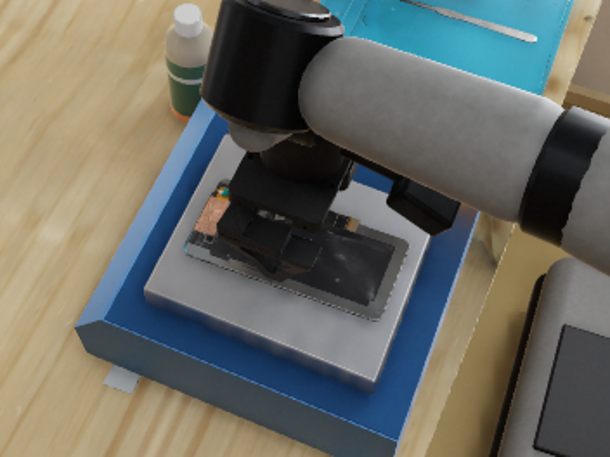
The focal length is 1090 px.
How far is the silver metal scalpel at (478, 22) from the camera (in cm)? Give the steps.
Real size: about 14.2 cm
Edges: (401, 0), (535, 39)
Apparent size = sqrt((535 - 401)^2 + (39 - 0)^2) = 140 px
Depth = focal length * real size / apparent size = 1090 * 14.2 / 140 = 110.6 cm
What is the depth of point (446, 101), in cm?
50.0
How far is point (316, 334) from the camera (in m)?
0.786
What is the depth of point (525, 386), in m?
1.539
